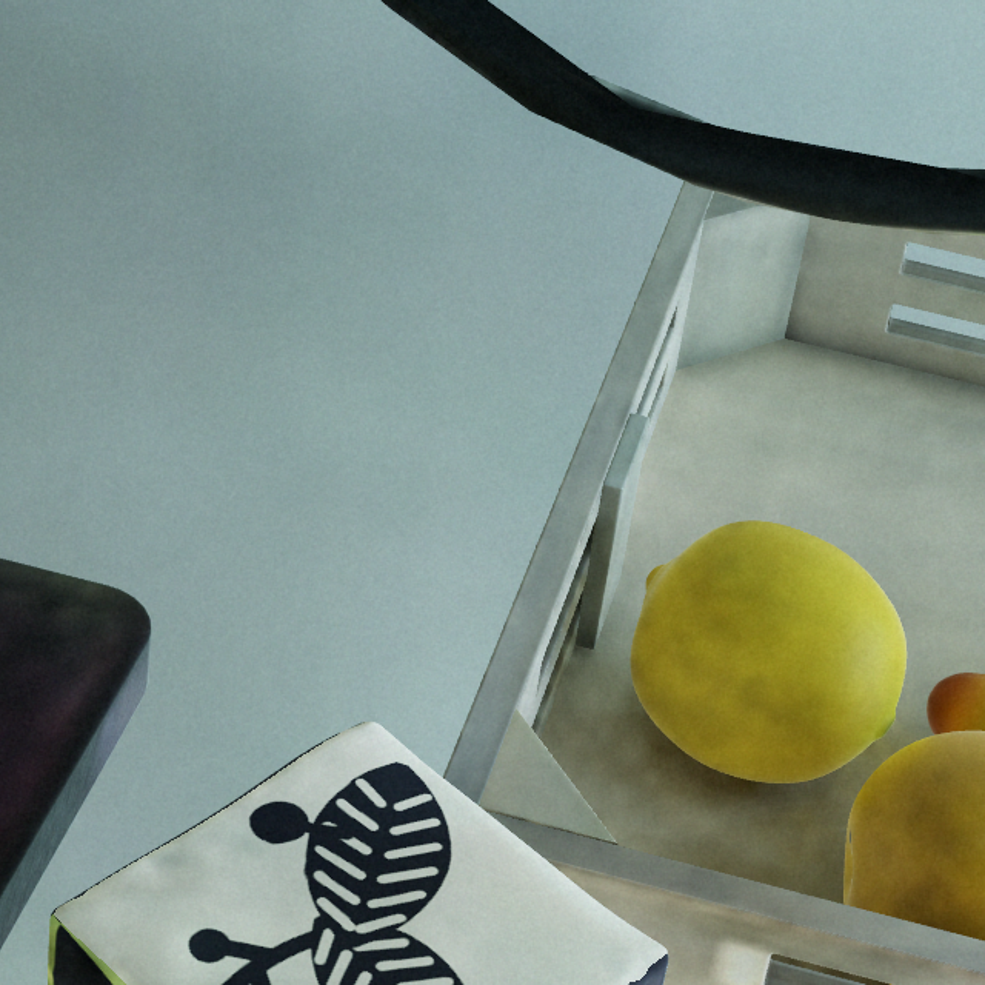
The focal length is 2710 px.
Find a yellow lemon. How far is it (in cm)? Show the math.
Pixel: (805, 633)
Edges: (637, 623), (903, 682)
Apparent size = √((903 - 637)² + (682 - 623)²) = 272 px
Real size ≈ 6.1 cm
Distance from the camera = focal length · real size / apparent size = 2710 · 6.1 / 272 = 60.8 cm
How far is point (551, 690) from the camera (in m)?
0.62
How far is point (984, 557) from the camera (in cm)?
70.0
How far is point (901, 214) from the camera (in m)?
0.21
